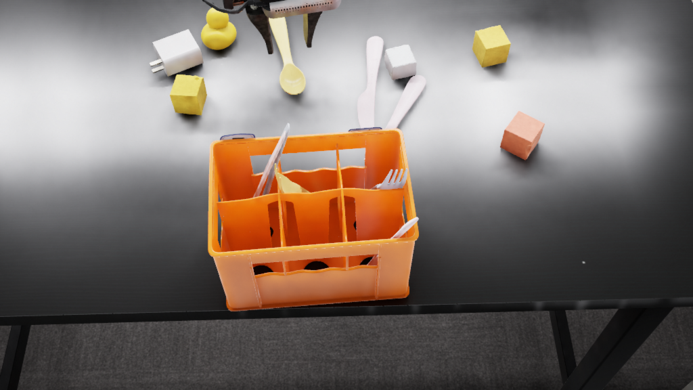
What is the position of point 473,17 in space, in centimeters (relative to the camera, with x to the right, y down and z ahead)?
(17.5, -24.4, 103.5)

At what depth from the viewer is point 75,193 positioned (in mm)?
880

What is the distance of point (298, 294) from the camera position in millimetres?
781

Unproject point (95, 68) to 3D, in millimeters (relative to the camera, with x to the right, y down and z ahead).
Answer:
(-331, -167, 987)

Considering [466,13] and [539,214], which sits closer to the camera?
[539,214]

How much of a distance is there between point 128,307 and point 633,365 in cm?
111.1

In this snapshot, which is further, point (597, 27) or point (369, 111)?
point (597, 27)

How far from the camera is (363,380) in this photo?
4.943 feet

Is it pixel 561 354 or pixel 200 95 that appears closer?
pixel 200 95

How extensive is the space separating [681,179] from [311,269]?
451 mm

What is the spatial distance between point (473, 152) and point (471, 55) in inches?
6.23

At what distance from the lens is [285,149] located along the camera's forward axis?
77.7 cm

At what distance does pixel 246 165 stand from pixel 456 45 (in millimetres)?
371

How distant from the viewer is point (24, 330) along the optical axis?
141.0 cm

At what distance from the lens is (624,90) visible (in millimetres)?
964

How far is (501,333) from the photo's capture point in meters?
1.560

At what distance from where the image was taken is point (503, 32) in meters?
0.972
